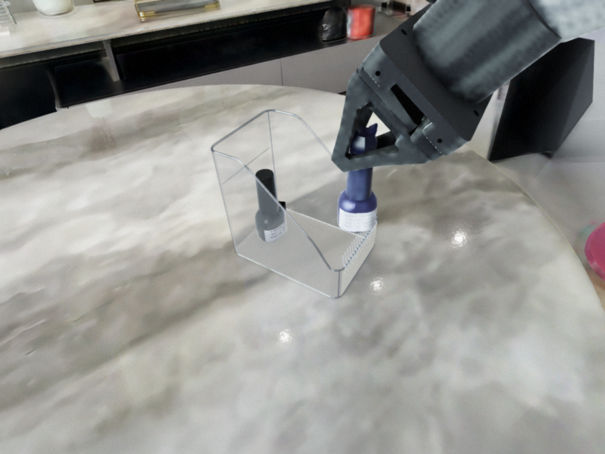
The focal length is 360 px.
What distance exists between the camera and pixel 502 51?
0.543 ft

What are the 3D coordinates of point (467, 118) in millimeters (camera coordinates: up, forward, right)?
(55, 185, 84)

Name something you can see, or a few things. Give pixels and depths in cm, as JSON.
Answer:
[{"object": "black pouch", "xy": [335, 23], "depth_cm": 118.6}, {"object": "red tin", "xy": [361, 23], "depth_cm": 123.3}, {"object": "blue small bottle", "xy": [365, 213], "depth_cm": 29.2}]

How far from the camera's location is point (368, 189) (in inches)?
11.18

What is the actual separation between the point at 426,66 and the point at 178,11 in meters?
1.00

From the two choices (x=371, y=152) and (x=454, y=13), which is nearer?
(x=454, y=13)

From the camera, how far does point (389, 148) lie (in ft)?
0.78

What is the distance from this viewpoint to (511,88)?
1076mm

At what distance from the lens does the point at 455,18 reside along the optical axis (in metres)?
0.17

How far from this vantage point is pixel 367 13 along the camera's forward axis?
121.4 cm

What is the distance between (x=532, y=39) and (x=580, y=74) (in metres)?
1.20

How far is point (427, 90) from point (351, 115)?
59mm

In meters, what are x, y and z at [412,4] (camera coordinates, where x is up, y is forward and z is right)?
(0.880, 1.430, 0.436)

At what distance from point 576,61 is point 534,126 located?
210 mm

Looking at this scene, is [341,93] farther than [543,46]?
Yes

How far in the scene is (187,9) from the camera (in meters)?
0.97

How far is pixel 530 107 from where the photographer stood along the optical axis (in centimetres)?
105.9

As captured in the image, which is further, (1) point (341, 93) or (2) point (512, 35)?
(1) point (341, 93)
